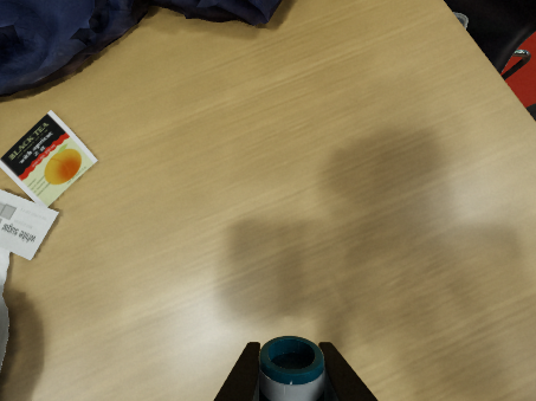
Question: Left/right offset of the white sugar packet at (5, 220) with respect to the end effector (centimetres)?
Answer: 20.4 centimetres to the left

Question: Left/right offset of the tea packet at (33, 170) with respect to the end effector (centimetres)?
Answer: 19.2 centimetres to the left

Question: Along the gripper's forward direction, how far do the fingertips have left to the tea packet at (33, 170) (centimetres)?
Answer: 13.6 centimetres

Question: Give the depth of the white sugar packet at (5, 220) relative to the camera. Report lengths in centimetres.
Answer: 20.6 centimetres

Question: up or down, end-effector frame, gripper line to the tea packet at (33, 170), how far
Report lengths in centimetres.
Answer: 3.5 centimetres up

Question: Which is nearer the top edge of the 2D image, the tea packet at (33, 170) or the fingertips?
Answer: the tea packet at (33, 170)

